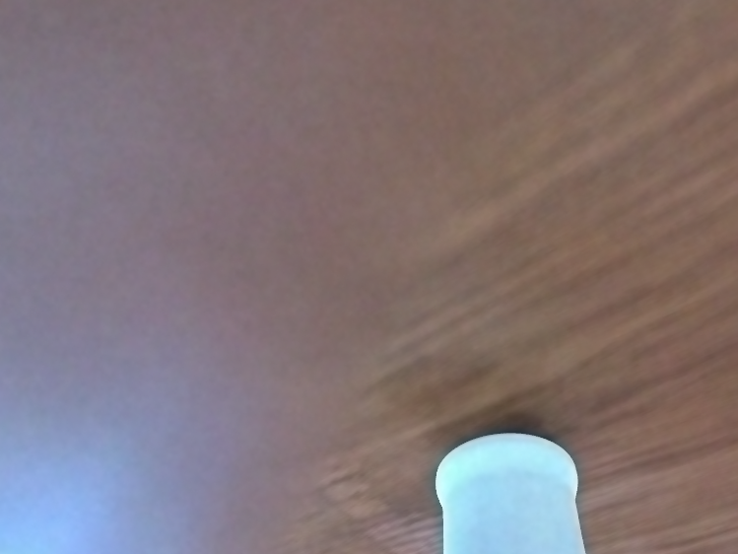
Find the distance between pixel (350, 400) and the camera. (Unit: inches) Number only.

4.0

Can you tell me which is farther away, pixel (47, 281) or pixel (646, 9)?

pixel (47, 281)

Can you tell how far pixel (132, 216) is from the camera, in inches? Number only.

3.2

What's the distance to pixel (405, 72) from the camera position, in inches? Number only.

2.4

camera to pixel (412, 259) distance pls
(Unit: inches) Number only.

3.1

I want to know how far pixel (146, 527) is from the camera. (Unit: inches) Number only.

5.8

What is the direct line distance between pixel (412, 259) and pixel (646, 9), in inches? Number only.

1.9

